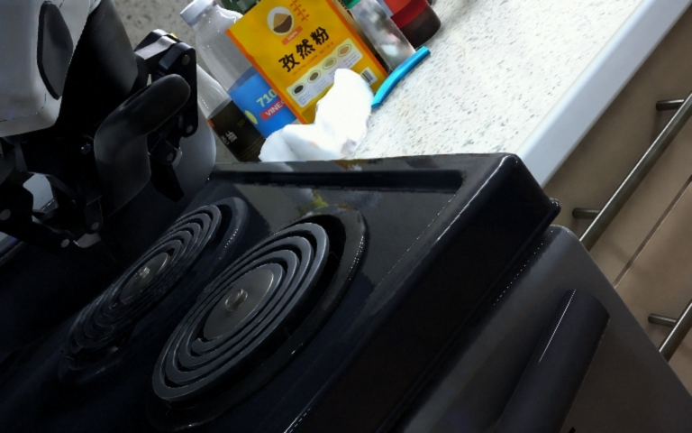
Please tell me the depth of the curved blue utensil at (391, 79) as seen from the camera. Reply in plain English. From the lens, the curved blue utensil at (391, 79) is about 81.0 cm away.
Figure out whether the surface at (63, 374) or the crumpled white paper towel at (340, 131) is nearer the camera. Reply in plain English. Between the crumpled white paper towel at (340, 131) and the surface at (63, 374), the one more in the foreground is the surface at (63, 374).
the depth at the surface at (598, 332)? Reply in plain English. Relative to the camera, the surface at (598, 332) sits at a depth of 36.1 cm.
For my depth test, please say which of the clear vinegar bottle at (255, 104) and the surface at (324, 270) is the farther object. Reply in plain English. Of the two, the clear vinegar bottle at (255, 104) and the surface at (324, 270), the farther is the clear vinegar bottle at (255, 104).
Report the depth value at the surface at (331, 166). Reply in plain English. Relative to the camera, the surface at (331, 166) sits at a depth of 54.6 cm.
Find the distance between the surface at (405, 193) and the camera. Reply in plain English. The surface at (405, 193) sits 43.6 cm from the camera.
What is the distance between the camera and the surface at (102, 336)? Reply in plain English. The surface at (102, 336) appears at a camera distance of 59.0 cm.
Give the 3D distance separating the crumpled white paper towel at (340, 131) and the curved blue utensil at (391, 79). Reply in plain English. Straight-line distance, the crumpled white paper towel at (340, 131) to the curved blue utensil at (391, 79): 11.0 cm.
